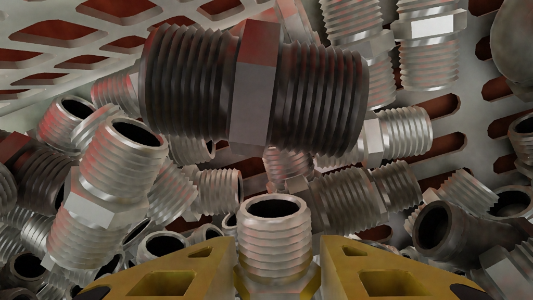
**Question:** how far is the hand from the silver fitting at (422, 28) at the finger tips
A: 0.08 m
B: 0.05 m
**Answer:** A

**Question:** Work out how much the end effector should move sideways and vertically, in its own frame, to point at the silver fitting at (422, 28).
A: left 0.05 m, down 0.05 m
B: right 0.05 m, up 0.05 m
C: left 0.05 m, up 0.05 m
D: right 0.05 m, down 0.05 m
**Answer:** B

